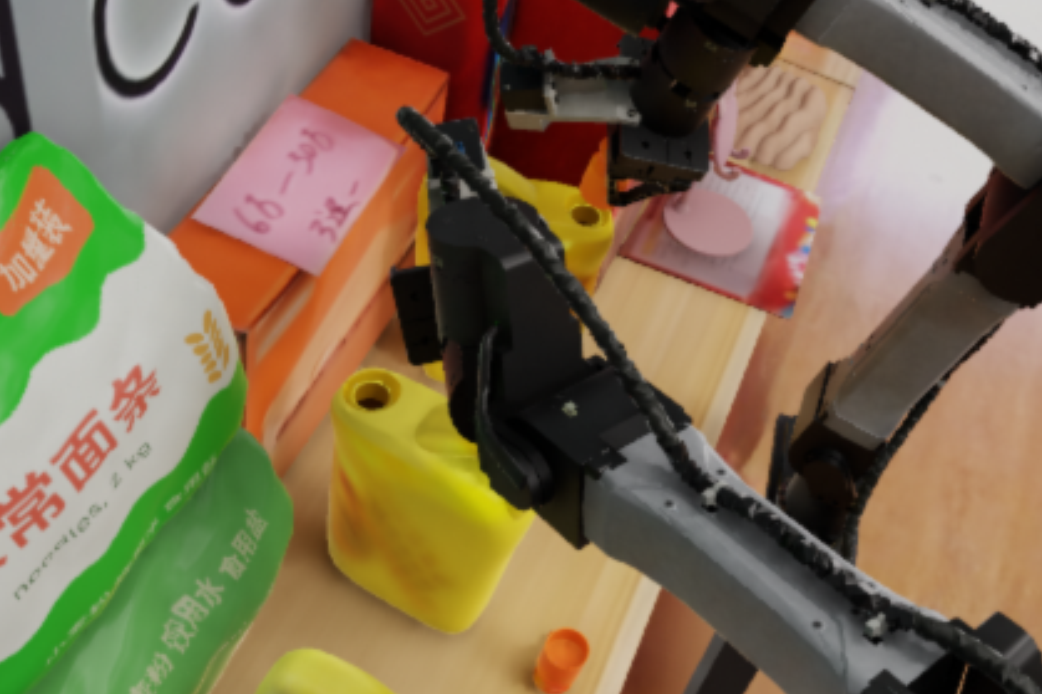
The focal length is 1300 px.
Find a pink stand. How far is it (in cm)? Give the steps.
Location: (697, 232)
Edge pixels: (666, 202), (748, 243)
Apparent span = √((748 - 666)² + (243 - 202)²) = 92 px
Physical span ≈ 9.5 cm
Distance = focal length × physical span / apparent span = 1300 × 9.5 / 92 = 134.2 cm
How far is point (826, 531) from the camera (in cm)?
108.9
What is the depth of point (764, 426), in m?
2.119
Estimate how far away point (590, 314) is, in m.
0.573
